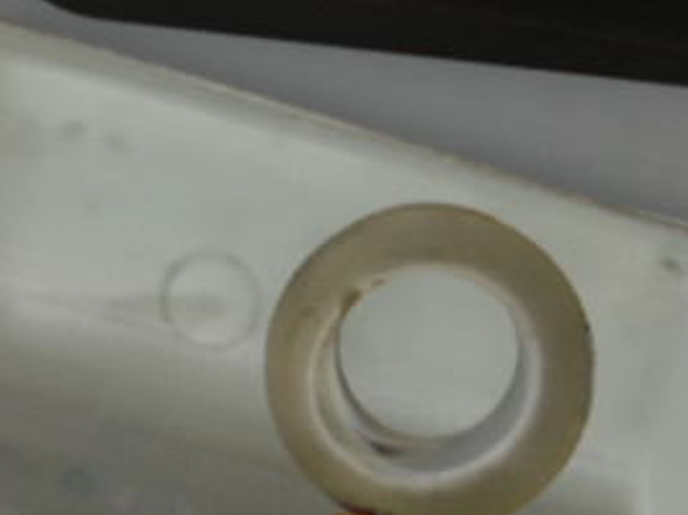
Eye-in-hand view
Looking at the picture, what's the actual width of the clear tape roll seen at (369, 482)? Report lengths in centimetres. 6.3 cm
